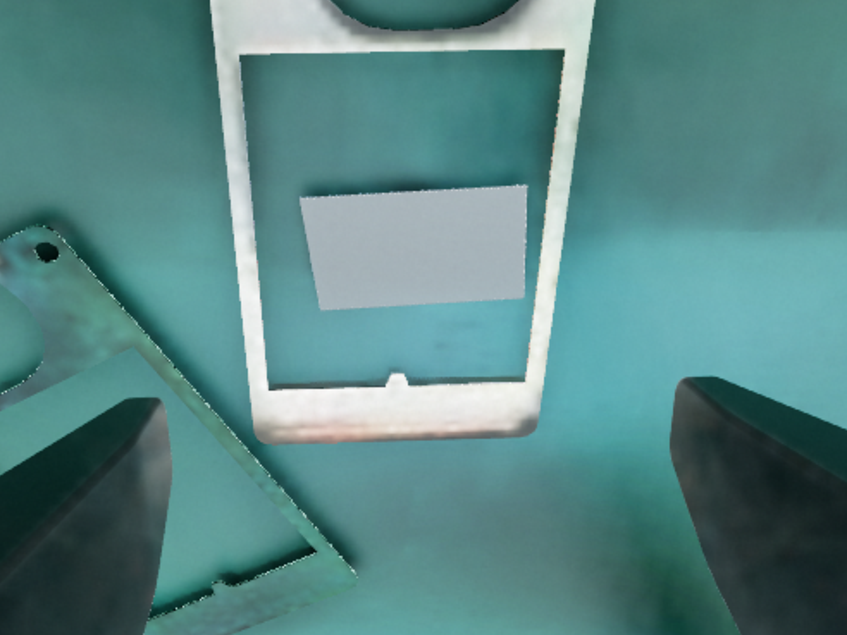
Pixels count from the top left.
The straight-line distance between the gripper tips and the flat rectangular sheet seen at <360, 264> is 42 mm.
